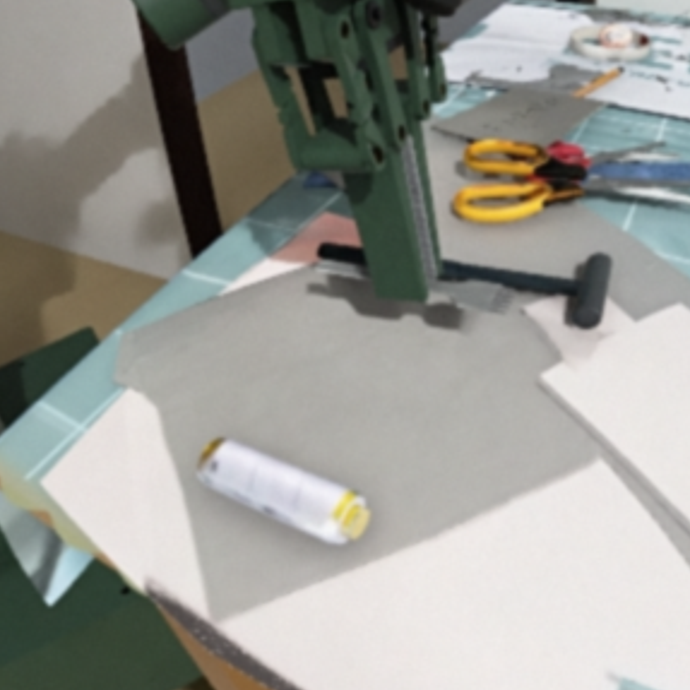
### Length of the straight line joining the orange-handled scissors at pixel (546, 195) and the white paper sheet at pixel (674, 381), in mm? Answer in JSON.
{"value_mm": 154}

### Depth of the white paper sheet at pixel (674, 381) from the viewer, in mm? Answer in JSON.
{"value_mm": 289}

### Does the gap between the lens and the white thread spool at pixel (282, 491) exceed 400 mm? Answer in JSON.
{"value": false}

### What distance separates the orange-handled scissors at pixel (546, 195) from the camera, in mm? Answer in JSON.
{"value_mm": 397}

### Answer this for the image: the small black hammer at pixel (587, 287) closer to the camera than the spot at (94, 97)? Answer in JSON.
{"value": true}

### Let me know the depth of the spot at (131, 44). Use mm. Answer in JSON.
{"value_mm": 1397}

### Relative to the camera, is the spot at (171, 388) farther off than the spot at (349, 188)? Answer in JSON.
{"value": true}

